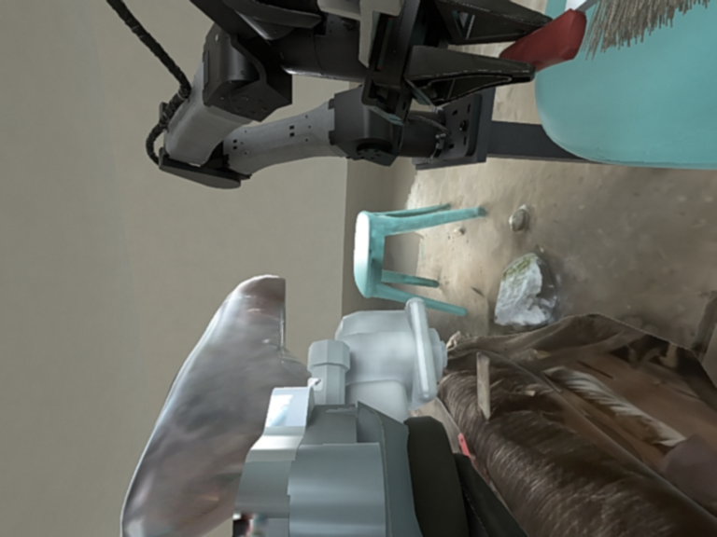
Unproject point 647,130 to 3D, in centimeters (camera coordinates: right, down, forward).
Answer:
(17.4, -8.3, 18.7)

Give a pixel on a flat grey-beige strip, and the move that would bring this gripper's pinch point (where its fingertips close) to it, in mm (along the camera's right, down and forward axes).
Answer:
(483, 389), offset (150, 91, 294)

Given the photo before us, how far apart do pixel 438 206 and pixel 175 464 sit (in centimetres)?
127.1

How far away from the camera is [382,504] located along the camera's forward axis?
0.149 feet

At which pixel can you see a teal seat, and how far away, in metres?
(368, 282), 1.128 metres

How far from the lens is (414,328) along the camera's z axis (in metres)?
0.10

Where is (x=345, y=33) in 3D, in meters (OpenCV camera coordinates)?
(-0.009, -0.167, 0.220)

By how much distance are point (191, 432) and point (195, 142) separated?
0.36 m

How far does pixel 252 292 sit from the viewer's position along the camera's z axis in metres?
0.76

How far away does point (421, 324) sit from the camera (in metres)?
0.10

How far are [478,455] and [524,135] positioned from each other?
436 mm

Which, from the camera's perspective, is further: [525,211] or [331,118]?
[525,211]

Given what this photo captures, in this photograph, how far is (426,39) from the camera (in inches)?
8.92

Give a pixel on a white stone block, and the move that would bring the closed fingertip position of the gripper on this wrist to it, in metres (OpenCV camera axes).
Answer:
(517,299), offset (0.396, 0.020, 0.689)

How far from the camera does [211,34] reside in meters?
0.29

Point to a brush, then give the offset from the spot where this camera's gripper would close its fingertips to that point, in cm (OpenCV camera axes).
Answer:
(554, 43), offset (10.1, -18.0, 7.8)

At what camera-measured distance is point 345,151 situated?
42.0cm

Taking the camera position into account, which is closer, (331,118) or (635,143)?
(635,143)

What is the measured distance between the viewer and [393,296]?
1174 millimetres

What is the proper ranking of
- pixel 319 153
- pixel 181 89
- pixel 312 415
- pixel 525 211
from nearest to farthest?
pixel 312 415 < pixel 181 89 < pixel 319 153 < pixel 525 211

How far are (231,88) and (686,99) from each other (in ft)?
1.05
